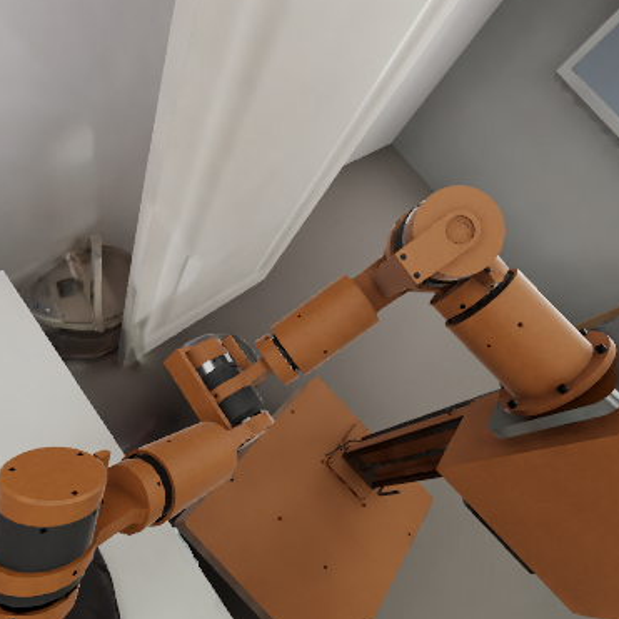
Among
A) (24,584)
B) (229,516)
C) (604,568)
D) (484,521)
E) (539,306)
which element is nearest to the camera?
(24,584)

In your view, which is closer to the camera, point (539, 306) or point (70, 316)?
point (539, 306)

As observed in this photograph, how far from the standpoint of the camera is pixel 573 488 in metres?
0.485

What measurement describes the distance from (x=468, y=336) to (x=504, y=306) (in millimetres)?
53

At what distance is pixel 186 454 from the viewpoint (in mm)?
377

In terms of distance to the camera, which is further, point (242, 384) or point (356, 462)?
point (356, 462)

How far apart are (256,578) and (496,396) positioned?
31.29 inches

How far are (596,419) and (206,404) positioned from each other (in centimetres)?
44.2

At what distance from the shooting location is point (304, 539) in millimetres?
1118

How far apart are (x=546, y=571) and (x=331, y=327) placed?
1.569 feet

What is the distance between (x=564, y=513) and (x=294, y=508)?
800mm

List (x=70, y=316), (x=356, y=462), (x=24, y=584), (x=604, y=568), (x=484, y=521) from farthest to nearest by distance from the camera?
(x=356, y=462), (x=70, y=316), (x=484, y=521), (x=604, y=568), (x=24, y=584)

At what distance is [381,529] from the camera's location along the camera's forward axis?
48.87 inches

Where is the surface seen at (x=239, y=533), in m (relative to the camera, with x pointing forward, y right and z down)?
(1.047, -0.197, 0.600)

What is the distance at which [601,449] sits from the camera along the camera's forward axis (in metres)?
0.437

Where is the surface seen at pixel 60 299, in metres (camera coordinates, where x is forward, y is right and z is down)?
(1.128, -0.725, -0.029)

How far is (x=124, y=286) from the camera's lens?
1.235 m

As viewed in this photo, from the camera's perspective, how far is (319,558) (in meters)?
1.114

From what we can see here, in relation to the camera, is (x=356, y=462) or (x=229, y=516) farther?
(x=356, y=462)

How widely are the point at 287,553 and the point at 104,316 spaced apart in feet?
2.819

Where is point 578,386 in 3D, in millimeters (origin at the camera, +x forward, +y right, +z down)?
(444, 276, 82)

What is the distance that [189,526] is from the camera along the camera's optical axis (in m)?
0.998

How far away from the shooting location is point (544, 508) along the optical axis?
527mm
